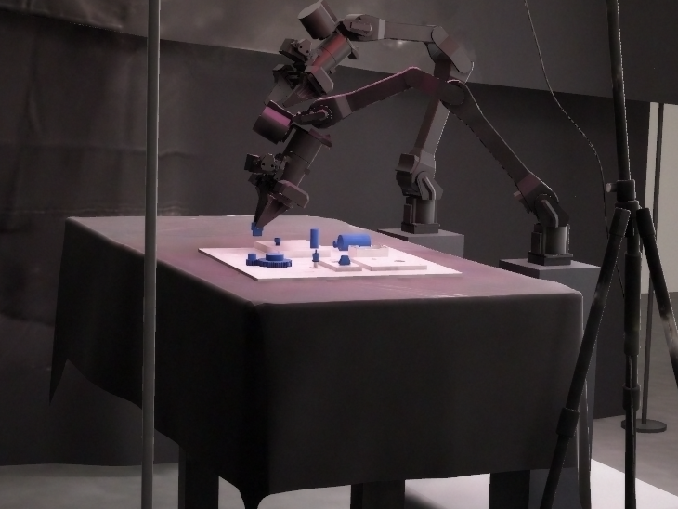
Query: Determine whether the spot at (355, 422) is positioned at a distance of less than 1m from the camera. True or false?
Result: false
Query: Which one's nearer, the spot at (393, 338) or the white task board @ (302, 253)?
Result: The spot at (393, 338) is closer to the camera.
Query: Tell me how far into the scene the large blue round gear @ (271, 262) sits, measured from the camera.
Result: The camera is 2.92m from the large blue round gear @ (271, 262).
Query: Tell me the distance from the viewpoint to the spot at (218, 356).
Result: Approximately 2.68m.
Query: Need depth of the light stand @ (632, 219) from the camera.
Result: Looks like 2.74m.
Query: I want to know how far the spot at (166, 341) is from the camera.
Result: Somewhere near 2.92m.
Query: What distance separates the spot at (294, 441) from the camera?
Result: Roughly 2.57m.
